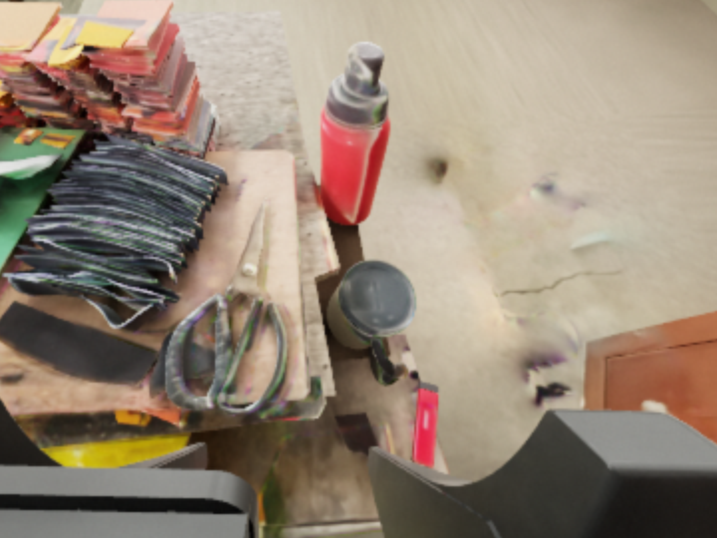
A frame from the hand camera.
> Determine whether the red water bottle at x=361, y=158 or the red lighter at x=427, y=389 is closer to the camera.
The red water bottle.
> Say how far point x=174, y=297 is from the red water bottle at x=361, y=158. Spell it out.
Two hundred seventy-one millimetres.
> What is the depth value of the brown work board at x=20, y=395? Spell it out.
Two hundred thirty-one millimetres.
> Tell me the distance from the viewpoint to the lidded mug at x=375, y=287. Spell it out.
Three hundred eighty-three millimetres.
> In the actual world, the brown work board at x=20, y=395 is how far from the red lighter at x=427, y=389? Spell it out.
Four hundred fifty-four millimetres.
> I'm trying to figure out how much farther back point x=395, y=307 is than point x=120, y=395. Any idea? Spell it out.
One hundred twenty-nine millimetres.
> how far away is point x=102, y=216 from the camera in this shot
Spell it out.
Two hundred ninety-five millimetres.
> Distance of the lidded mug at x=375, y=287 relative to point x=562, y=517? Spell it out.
Three hundred thirty-three millimetres.
